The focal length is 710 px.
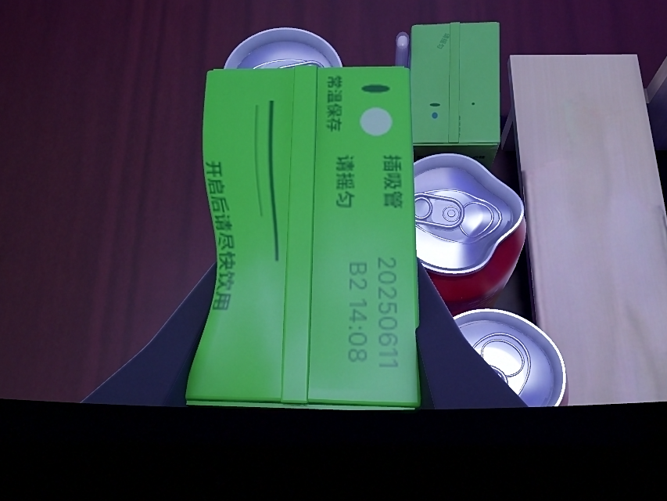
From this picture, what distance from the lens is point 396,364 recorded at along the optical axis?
4.37 inches

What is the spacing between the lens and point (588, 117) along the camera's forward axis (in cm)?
36.6

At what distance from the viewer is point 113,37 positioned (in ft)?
1.54

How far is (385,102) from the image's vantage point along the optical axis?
130 millimetres

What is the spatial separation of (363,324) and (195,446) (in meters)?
0.09

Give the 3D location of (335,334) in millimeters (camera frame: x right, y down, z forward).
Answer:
(0, 14, 114)

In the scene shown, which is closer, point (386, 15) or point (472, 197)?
point (472, 197)

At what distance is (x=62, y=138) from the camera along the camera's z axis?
0.44m

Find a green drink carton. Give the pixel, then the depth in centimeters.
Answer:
(349,160), 12.5 centimeters

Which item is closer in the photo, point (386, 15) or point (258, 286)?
point (258, 286)

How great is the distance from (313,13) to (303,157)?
1.220 ft

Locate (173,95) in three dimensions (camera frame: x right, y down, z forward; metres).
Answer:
(-0.101, -0.098, 0.449)

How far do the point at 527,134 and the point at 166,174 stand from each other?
8.32 inches

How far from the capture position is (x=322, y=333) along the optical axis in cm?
11.4

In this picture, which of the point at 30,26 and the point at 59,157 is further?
the point at 30,26

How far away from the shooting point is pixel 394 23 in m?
0.46

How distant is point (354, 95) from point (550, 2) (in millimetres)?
389

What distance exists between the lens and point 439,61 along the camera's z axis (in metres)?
0.33
